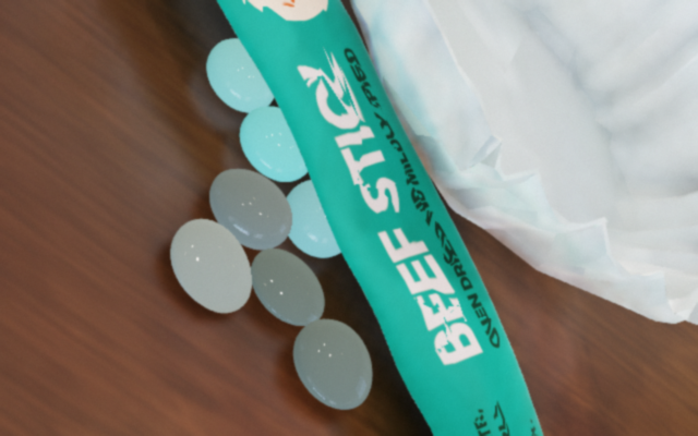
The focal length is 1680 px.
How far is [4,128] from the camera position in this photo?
34.1 cm

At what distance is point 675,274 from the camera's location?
1.383 feet

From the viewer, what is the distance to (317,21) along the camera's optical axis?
385 mm

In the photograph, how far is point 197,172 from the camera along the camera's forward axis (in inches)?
14.53

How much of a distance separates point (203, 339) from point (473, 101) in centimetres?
7.4

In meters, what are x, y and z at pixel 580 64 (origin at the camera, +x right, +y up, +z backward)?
(0.067, 0.044, -0.484)

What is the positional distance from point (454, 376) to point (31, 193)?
0.097m

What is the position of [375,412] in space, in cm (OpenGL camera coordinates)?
(0.6, -4.2, -36.4)

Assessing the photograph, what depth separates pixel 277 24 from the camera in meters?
0.379

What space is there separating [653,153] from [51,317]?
0.678 ft

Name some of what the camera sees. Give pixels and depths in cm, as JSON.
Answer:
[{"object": "glass bead", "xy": [208, 251], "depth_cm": 34.9}, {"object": "green packaging", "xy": [322, 62], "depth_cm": 38.0}]

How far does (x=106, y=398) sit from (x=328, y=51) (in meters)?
0.104

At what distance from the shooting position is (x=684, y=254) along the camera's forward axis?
427mm

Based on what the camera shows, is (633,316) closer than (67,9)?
No

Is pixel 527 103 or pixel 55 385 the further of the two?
pixel 527 103

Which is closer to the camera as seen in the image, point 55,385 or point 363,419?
point 55,385

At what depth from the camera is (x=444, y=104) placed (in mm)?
363

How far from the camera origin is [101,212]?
0.345 metres
